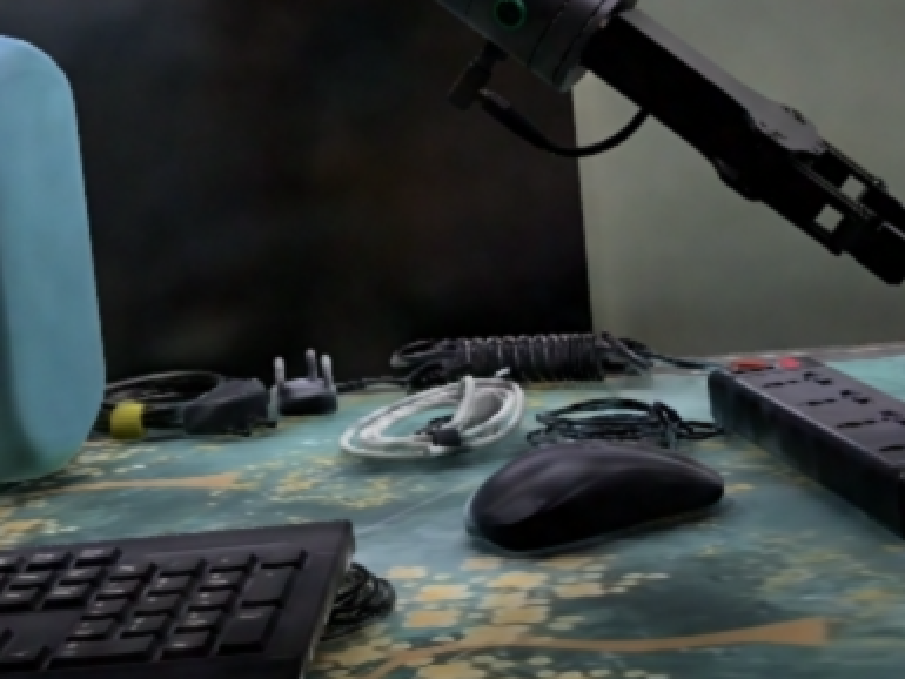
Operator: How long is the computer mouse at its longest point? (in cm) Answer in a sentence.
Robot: Along its longest axis, the computer mouse measures 10.3 centimeters.
